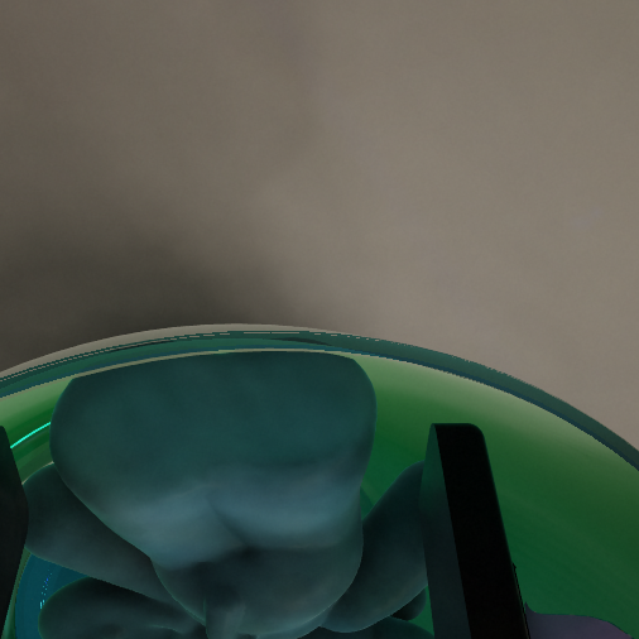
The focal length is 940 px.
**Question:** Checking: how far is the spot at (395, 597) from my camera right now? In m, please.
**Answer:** ~0.144 m

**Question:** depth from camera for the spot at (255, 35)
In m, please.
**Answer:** ~0.167 m

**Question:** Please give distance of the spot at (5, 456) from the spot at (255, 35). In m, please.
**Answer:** ~0.087 m

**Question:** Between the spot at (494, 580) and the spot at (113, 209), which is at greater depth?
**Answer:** the spot at (113, 209)

